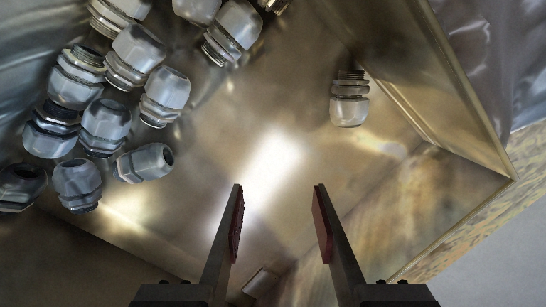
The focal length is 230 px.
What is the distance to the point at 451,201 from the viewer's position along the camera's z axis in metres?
0.177

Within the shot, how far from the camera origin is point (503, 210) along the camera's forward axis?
0.914ft

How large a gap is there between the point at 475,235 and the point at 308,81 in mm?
290

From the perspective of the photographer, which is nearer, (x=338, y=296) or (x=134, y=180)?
(x=338, y=296)

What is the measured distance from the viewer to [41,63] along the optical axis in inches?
6.24

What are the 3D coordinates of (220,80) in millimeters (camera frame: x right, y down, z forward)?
(-45, -63, 200)

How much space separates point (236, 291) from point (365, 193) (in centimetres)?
19.8

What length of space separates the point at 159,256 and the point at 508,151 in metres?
0.399

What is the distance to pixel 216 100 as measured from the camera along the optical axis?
0.205 metres

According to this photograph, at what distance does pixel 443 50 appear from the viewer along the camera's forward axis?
0.105 meters

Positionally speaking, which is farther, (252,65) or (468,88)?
(252,65)

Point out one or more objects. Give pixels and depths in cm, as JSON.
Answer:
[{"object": "gland", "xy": [348, 81], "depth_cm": 18.0}]

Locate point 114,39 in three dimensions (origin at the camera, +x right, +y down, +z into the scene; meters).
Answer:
(-0.110, -0.079, 0.161)

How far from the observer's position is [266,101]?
0.685 feet

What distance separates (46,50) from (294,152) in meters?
0.200

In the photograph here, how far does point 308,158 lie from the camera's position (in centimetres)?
23.2

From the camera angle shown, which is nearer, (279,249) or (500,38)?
(500,38)

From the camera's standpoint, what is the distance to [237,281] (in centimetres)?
28.4
